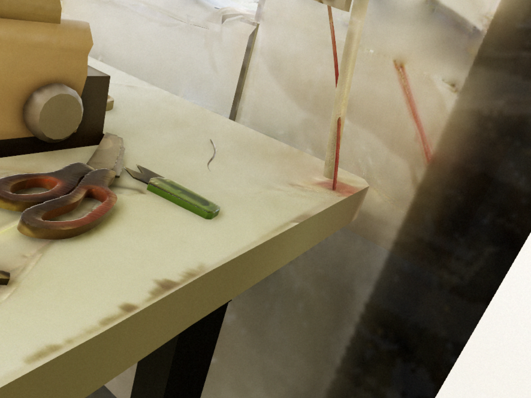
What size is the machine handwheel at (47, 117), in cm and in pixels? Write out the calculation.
Physical span ~ 5.8 cm
Endpoints: (32, 133), (75, 90)
Span in pixels = sqrt((75 - 32)**2 + (133 - 90)**2) = 61 px
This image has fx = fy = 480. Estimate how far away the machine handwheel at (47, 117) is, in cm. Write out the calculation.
Distance = focal length * physical span / span in pixels = 480 * 5.8 / 61 = 45.6 cm
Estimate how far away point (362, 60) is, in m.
0.628
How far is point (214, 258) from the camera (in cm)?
35.5
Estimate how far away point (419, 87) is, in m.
0.591
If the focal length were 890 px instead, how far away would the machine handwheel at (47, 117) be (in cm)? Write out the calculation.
Distance = focal length * physical span / span in pixels = 890 * 5.8 / 61 = 84.6 cm
